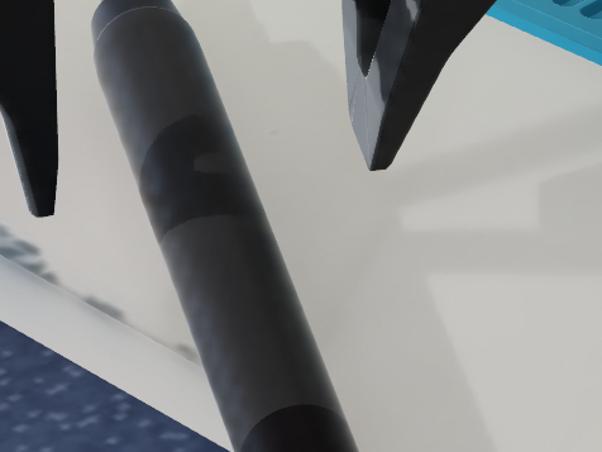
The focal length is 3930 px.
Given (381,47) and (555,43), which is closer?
(381,47)

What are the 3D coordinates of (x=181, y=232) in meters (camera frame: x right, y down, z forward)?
(-0.018, 0.001, 0.595)

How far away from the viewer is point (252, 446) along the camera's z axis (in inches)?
21.64

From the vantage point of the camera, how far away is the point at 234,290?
0.577 m

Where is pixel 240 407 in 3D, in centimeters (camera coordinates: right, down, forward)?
(-0.9, 2.6, 55.7)

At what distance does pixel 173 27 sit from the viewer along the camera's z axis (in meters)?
0.644

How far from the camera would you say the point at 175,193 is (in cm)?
60.3

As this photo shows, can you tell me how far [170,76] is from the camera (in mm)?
629

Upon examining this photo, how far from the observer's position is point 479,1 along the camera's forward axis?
565 mm

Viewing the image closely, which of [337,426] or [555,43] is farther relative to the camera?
[555,43]

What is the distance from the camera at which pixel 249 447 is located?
0.550 m

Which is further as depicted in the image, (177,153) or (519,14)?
(519,14)

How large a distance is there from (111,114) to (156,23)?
18 millimetres

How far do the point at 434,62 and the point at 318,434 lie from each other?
65 millimetres

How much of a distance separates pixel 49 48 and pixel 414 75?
0.195 ft

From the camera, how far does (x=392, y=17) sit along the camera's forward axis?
22.78 inches

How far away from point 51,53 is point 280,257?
0.057 metres
